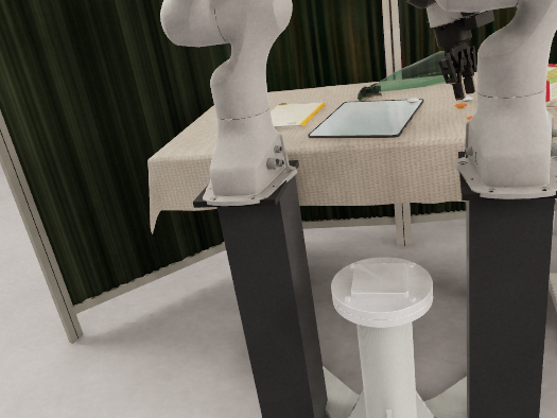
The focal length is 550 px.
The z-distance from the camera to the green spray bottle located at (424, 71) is 1.60 m.
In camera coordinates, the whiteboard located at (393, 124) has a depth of 1.35 m.
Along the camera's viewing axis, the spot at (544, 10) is 0.87 m out.
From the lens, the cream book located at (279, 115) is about 1.58 m away.
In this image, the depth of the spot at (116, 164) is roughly 1.89 m.
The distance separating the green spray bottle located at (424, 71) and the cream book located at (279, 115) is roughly 0.44 m.
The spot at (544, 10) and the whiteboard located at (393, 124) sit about 0.51 m from each other.
